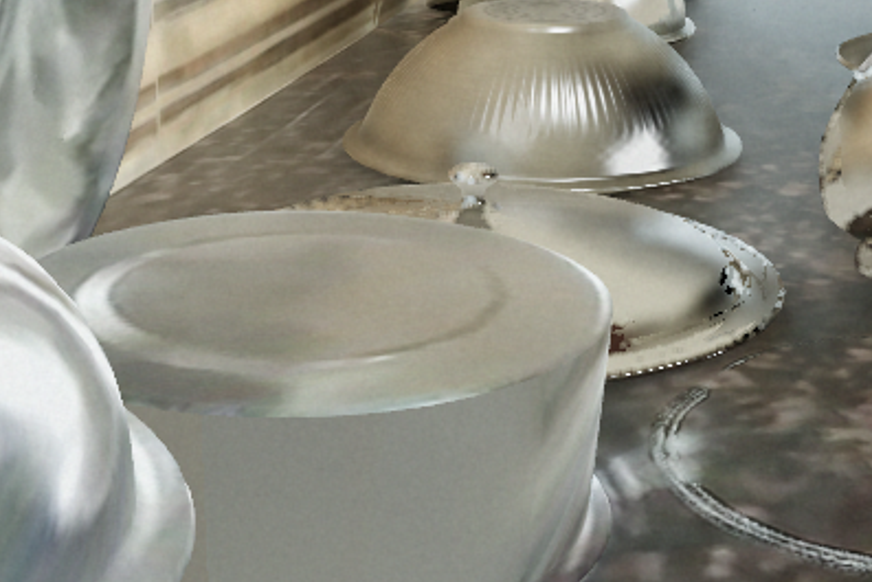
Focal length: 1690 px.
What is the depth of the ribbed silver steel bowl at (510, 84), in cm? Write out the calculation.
True size ≈ 14.9 cm
Opposite edges: (382, 83), (711, 104)
Size in pixels = √((711 - 382)² + (104 - 83)²) = 330 px
Depth = focal length × true size / size in pixels = 1690 × 14.9 / 330 = 76.3 cm
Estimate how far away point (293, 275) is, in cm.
43.3
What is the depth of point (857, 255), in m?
0.53
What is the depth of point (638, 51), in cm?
74.8
